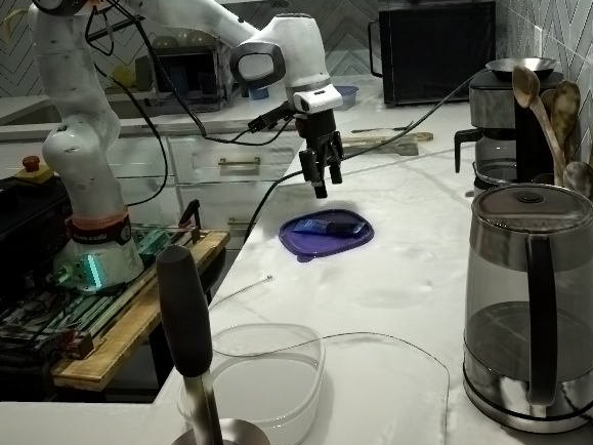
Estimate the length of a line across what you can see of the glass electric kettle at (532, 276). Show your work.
Actual size ≈ 24.6 cm
Opposite edges: (532, 183), (532, 416)
Size in the image = 416 - 183 = 233 px
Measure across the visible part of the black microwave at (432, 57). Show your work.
Actual size ≈ 32.6 cm
Opposite edges: (431, 4), (433, 104)
Size in the image = √((433 - 431)² + (104 - 4)²) = 100 px
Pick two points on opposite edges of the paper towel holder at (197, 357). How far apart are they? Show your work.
Actual size ≈ 2.6 cm
Opposite edges: (172, 358), (212, 353)
Size in the image = √((212 - 172)² + (358 - 353)²) = 40 px
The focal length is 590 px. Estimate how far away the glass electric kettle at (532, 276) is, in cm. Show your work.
Depth = focal length × actual size / size in the image = 590 × 24.6 / 233 = 62.3 cm
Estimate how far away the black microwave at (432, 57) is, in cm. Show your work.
Depth = focal length × actual size / size in the image = 590 × 32.6 / 100 = 192.3 cm
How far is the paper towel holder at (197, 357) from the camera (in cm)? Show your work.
Depth = focal length × actual size / size in the image = 590 × 2.6 / 40 = 38.4 cm
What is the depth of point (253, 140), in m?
2.074
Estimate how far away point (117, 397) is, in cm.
208.3
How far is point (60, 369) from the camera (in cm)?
112.0
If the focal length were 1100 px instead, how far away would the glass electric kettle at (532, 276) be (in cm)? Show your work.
Depth = focal length × actual size / size in the image = 1100 × 24.6 / 233 = 116.1 cm
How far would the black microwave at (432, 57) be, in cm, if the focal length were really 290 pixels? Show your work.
Depth = focal length × actual size / size in the image = 290 × 32.6 / 100 = 94.5 cm
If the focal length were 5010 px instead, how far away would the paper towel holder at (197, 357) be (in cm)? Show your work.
Depth = focal length × actual size / size in the image = 5010 × 2.6 / 40 = 325.6 cm
